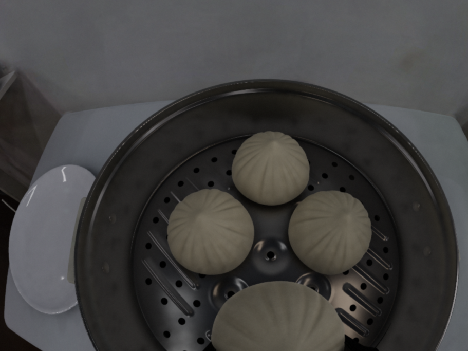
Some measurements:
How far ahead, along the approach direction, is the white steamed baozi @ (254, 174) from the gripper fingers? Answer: 8.2 centimetres
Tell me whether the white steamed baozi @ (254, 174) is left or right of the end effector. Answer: left
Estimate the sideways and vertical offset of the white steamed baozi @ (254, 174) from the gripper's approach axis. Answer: 1.4 centimetres to the left and 9.9 centimetres up
